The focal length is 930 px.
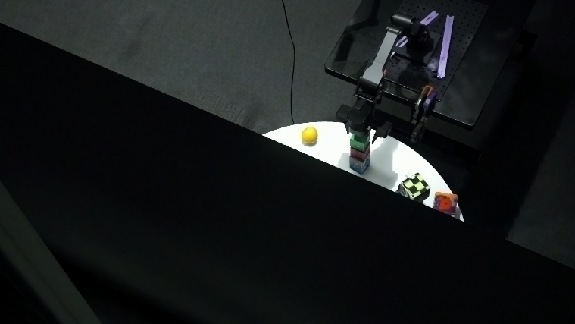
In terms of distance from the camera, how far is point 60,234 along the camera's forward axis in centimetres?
218.4

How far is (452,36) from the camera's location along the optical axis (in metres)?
3.472

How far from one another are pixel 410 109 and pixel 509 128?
456 millimetres

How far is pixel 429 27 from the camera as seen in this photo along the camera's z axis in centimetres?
335.8

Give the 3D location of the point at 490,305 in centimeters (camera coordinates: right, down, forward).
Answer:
(28.0, 19.8, 128.9)

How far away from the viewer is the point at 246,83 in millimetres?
4441

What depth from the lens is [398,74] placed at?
341.1 cm

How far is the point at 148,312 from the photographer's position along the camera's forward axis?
243.6 cm

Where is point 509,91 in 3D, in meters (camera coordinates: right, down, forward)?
(1.028, -0.326, 4.327)

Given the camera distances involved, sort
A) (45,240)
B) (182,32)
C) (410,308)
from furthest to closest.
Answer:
(182,32) → (45,240) → (410,308)

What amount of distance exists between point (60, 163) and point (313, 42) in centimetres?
291.9

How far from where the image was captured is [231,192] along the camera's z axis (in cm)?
141.5

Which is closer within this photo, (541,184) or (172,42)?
(541,184)

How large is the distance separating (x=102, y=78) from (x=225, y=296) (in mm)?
759

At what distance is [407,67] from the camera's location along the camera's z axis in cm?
342.2

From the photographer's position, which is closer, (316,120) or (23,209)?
(23,209)

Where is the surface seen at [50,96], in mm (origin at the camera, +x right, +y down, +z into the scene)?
(-369, -101, 1454)

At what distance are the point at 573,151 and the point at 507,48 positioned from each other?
0.926 metres

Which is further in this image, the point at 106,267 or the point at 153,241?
the point at 106,267

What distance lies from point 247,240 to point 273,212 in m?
0.184

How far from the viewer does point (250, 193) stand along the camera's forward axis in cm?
137.9

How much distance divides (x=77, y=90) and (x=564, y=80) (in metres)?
3.373

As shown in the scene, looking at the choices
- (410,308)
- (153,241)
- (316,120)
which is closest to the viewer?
(410,308)
